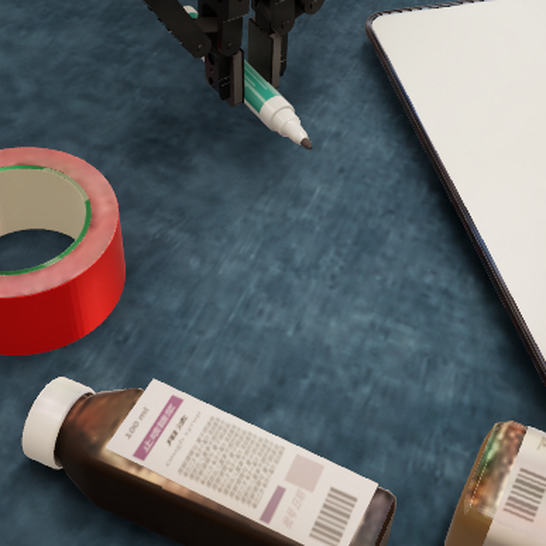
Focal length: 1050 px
The red tape roll at (13, 311) is how far from the camera?
Answer:
0.494 metres
If you measured from the camera, would the spot at pixel (287, 525) or the marker at (265, 110) be closer?
Answer:
the spot at pixel (287, 525)
How far from the red tape roll at (13, 311) is the dark brown bottle at (263, 505)?
Answer:
0.157 metres
How far from the camera would you say the dark brown bottle at (263, 505) is?
Answer:
0.424 metres
does the spot at pixel (210, 435) exceed 1 metre in distance from the camera
Answer:
no
Please compute the straight-line distance between the spot at pixel (44, 450) and the marker at (265, 110).
Answer:
0.214 metres
How far from the spot at pixel (287, 525) is the spot at pixel (143, 436)?
Answer:
0.072 metres
